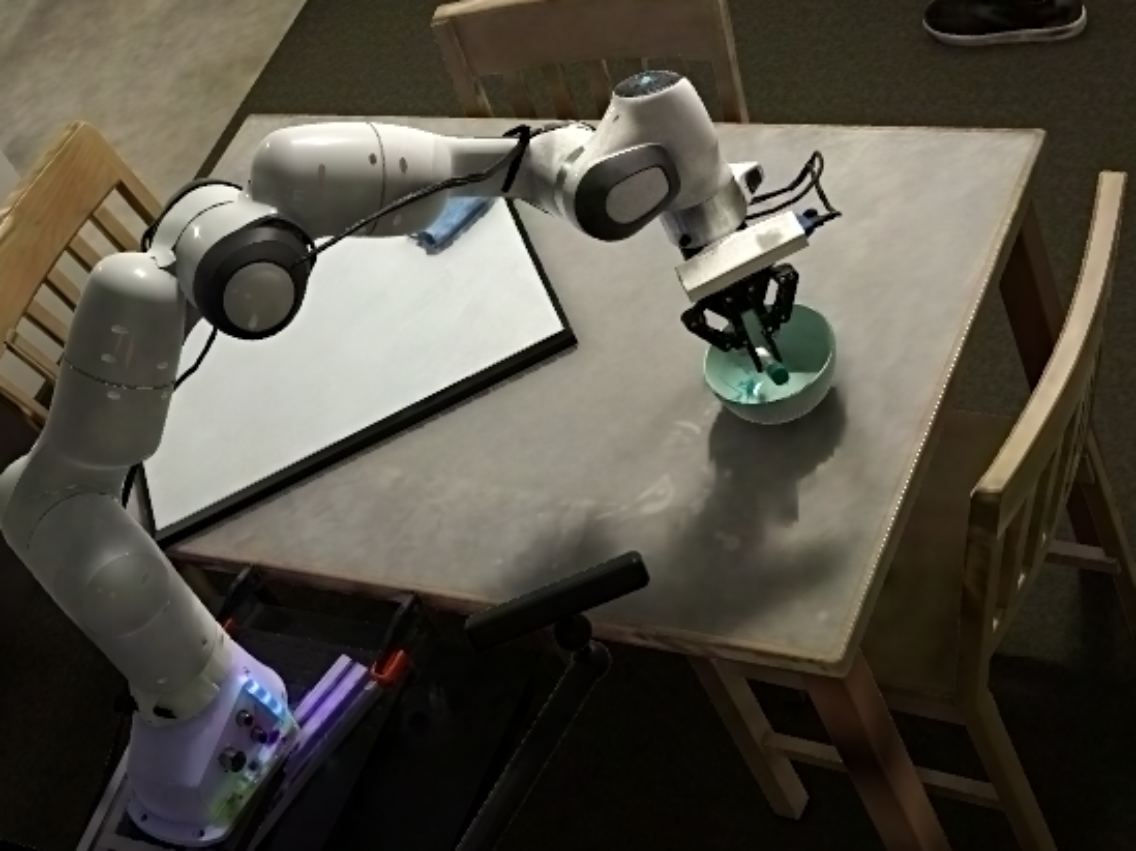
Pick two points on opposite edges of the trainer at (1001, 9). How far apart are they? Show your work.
Actual size ≈ 28.4 cm
Opposite edges: (923, 16), (1081, 2)
Size in pixels = √((1081 − 923)² + (16 − 2)²) = 159 px
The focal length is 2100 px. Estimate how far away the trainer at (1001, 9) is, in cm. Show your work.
Distance from the camera = focal length × actual size / size in pixels = 2100 × 28.4 / 159 = 375.1 cm
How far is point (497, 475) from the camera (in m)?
2.45
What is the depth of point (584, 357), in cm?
251.9
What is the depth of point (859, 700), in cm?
222.8
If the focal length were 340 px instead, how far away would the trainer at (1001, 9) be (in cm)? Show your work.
Distance from the camera = focal length × actual size / size in pixels = 340 × 28.4 / 159 = 60.7 cm
